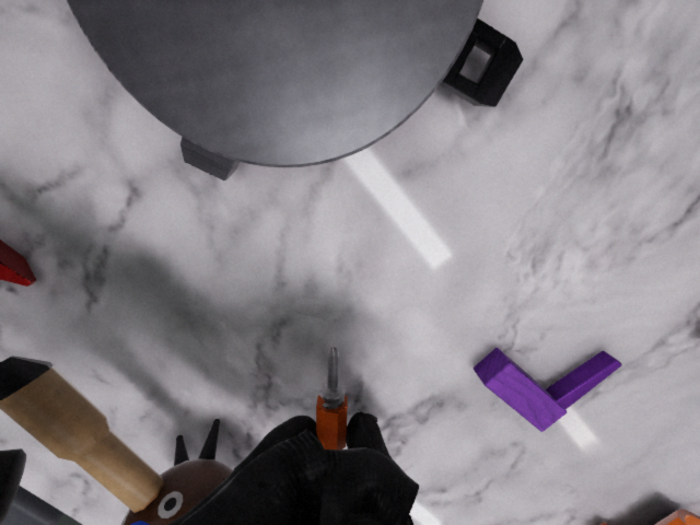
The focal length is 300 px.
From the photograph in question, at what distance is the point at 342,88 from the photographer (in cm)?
9.6

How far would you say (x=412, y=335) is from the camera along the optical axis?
161 mm

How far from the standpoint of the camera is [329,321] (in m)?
0.158

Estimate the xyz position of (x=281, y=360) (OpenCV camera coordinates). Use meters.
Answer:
(-0.039, 0.055, 0.167)

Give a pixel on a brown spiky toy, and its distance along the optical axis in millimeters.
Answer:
(72,412), 123 millimeters

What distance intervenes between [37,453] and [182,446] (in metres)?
0.105

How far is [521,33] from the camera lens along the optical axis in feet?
0.376

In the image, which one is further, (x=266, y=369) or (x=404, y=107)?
(x=266, y=369)

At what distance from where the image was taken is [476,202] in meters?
0.136

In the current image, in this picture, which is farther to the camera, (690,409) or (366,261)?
(690,409)

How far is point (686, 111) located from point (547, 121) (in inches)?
2.23

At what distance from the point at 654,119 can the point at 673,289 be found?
3.38 inches

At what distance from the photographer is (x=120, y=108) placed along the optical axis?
0.125m

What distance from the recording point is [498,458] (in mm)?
191

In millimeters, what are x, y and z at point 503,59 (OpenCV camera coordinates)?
(51, -67, 98)

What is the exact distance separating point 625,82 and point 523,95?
1.59 inches

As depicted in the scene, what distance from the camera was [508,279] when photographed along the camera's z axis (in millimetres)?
149

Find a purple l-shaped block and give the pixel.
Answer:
(525,388)

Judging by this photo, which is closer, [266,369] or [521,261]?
[521,261]
